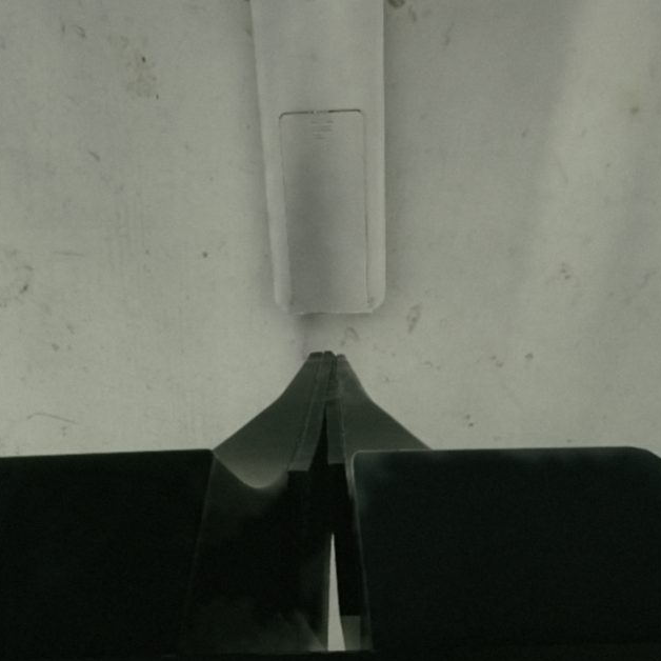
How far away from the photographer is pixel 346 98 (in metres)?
0.152

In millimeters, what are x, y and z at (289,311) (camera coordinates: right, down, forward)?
(-13, -6, 178)

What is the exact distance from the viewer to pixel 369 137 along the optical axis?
0.156m

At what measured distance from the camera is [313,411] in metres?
0.103

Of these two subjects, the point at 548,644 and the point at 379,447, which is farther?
the point at 379,447

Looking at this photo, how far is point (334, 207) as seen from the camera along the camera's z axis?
0.164 metres

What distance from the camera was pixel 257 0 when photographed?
14.3 cm

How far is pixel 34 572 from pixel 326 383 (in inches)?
3.45

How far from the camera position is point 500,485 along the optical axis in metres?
0.035

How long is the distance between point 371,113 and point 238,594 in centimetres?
13.7

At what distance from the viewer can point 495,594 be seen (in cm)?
3.1

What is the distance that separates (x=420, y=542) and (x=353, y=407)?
0.072 meters

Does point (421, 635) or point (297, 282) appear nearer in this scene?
point (421, 635)

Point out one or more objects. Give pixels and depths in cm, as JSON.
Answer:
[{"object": "white remote control", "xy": [324, 64], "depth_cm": 14.9}, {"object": "battery cover", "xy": [337, 249], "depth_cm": 16.9}]

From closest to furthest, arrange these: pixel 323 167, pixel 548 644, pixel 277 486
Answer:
pixel 548 644 < pixel 277 486 < pixel 323 167

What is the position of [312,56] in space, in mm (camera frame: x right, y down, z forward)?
(-5, -75, 148)

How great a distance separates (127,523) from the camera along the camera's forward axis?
34mm
